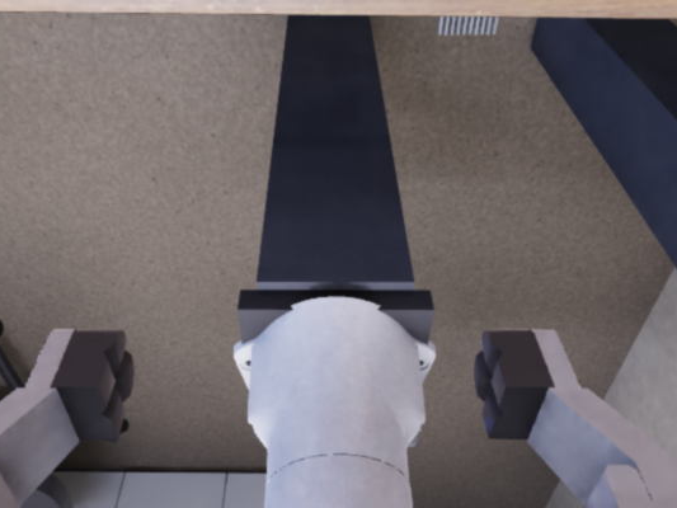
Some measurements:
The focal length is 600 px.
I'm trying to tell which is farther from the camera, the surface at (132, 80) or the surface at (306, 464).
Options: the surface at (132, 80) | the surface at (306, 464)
the surface at (132, 80)
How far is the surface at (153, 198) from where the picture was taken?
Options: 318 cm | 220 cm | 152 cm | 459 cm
152 cm
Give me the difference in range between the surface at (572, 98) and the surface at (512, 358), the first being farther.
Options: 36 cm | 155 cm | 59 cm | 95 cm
95 cm
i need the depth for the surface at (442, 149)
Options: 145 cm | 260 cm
145 cm
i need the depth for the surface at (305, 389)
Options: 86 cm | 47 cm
47 cm
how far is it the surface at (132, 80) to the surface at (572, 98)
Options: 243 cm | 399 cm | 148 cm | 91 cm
91 cm
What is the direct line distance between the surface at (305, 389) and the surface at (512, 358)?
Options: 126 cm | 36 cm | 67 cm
36 cm
